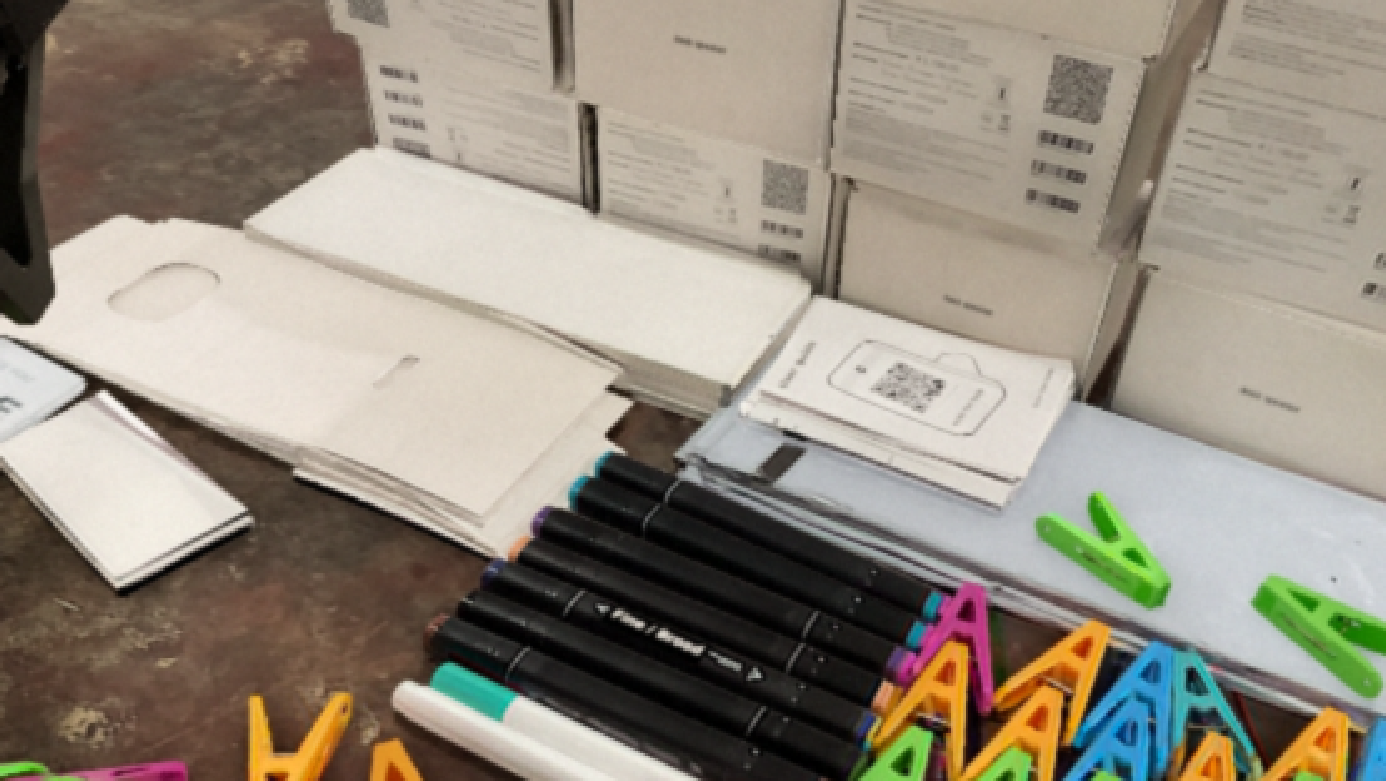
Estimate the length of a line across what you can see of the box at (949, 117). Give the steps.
Physical size ≈ 13.6 cm
Endpoints: (831, 104), (1155, 140)
Size in the image = √((1155 - 831)² + (140 - 104)²) = 326 px
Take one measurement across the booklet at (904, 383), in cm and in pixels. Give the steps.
Physical size ≈ 12.2 cm
Endpoints: (785, 344), (1048, 431)
Size in the image = √((1048 - 785)² + (431 - 344)²) = 277 px
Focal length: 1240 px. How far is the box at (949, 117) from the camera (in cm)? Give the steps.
Depth = focal length · physical size / size in the image = 1240 · 13.6 / 326 = 51.7 cm
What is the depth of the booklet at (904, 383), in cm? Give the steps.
Depth = focal length · physical size / size in the image = 1240 · 12.2 / 277 = 54.6 cm
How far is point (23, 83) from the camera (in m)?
0.294
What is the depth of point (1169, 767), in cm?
42.6
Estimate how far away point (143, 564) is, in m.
0.455
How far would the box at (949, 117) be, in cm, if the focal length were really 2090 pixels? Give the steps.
Depth = focal length · physical size / size in the image = 2090 · 13.6 / 326 = 87.2 cm
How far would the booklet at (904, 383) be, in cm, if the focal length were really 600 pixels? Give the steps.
Depth = focal length · physical size / size in the image = 600 · 12.2 / 277 = 26.4 cm
